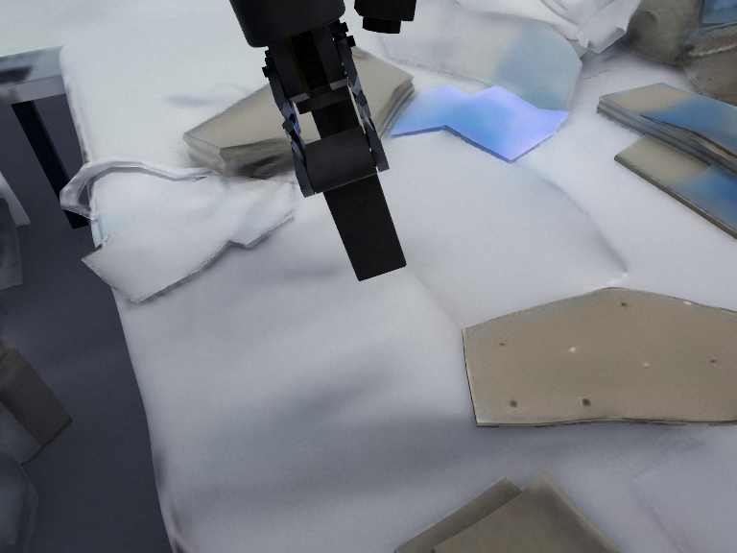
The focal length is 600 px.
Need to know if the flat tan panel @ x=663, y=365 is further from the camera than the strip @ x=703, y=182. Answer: No.
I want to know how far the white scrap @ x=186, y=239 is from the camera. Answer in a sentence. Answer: In camera coordinates, the white scrap @ x=186, y=239 has a depth of 15.9 in.
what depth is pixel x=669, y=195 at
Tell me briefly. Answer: Pixel x=669, y=195 lies at roughly 17.3 in from the camera.
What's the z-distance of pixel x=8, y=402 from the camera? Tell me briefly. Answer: Judging by eye, pixel x=8, y=402 is 40.6 in from the camera.
